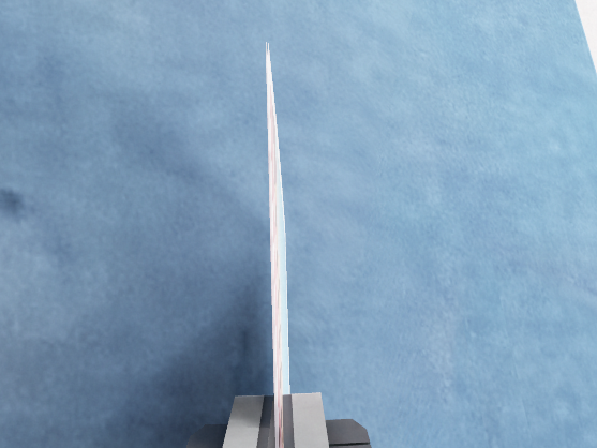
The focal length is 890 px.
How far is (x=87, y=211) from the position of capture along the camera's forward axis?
230mm

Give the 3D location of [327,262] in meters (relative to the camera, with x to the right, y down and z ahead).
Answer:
(0.009, 0.011, 0.266)

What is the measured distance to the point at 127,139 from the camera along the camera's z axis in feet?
0.804

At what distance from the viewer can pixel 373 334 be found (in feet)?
0.868

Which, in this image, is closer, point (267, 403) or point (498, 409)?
point (267, 403)

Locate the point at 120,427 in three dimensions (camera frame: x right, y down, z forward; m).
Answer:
(-0.043, 0.049, 0.213)

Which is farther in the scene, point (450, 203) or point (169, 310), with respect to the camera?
point (450, 203)

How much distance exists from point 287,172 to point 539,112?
0.435 feet

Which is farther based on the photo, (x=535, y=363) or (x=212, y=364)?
(x=535, y=363)

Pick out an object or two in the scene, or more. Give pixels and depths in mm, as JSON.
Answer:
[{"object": "picture card", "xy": [272, 241], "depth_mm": 163}]

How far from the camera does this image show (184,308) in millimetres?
234

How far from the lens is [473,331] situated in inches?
11.30

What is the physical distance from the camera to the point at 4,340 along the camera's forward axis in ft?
0.677

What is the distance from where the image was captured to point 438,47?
1.098 ft

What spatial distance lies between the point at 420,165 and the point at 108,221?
11.8 centimetres

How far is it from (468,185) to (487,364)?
0.066m

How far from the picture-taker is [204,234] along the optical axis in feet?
0.809

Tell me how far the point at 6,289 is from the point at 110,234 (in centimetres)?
3.1
